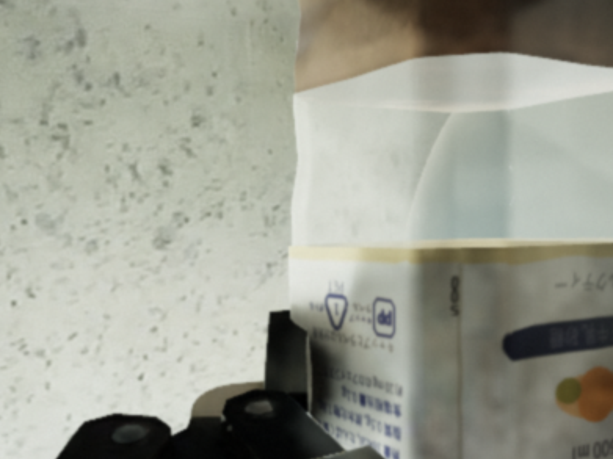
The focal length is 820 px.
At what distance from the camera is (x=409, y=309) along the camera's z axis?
124mm

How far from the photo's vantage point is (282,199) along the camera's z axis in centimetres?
39.5

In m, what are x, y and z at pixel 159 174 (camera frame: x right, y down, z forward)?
(-0.065, -0.024, 0.371)

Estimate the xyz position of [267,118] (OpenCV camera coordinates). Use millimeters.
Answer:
(-18, -52, 393)

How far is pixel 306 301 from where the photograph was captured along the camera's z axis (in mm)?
151

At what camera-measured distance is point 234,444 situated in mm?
115

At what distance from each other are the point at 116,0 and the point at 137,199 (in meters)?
0.085

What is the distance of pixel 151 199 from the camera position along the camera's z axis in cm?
36.9

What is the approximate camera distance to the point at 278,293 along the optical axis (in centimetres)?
39.3

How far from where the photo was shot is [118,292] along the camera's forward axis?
362mm

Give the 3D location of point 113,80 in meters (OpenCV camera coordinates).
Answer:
(-0.083, -0.063, 0.364)

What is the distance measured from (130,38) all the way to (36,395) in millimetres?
159

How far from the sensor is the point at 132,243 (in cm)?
36.5

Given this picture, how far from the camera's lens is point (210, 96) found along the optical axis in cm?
38.2

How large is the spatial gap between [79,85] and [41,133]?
2.6 cm

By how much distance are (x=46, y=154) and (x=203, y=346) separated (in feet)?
0.354
